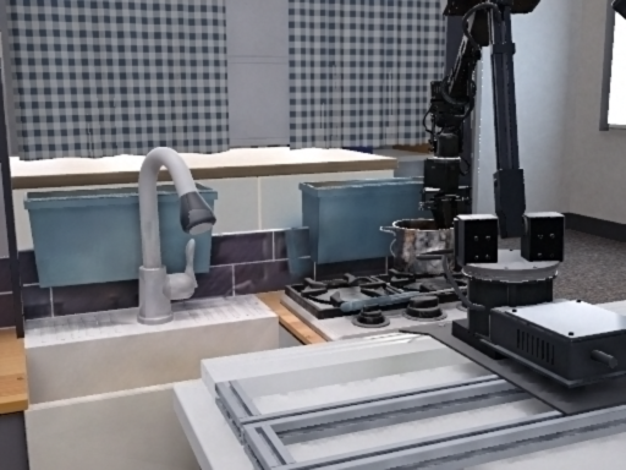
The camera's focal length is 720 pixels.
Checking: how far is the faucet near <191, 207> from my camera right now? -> 0.838 meters
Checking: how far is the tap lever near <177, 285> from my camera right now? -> 0.962 meters
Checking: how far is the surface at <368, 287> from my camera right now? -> 1.023 meters
